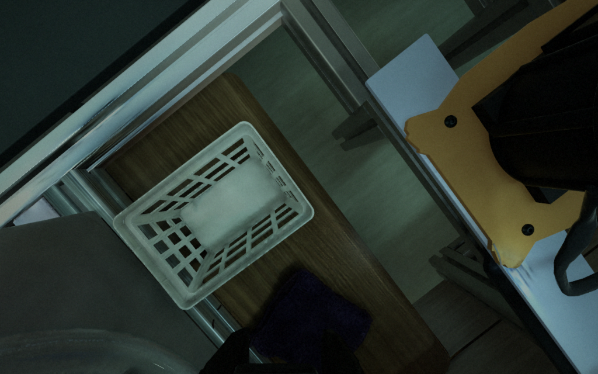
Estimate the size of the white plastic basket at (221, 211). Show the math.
Real size ≈ 14.9 cm
Opposite edges: (146, 267), (282, 165)
Apparent size = sqrt((282 - 146)^2 + (267 - 165)^2) = 170 px
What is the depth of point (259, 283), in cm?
28.2
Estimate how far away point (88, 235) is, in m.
0.21
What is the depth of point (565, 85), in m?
0.13
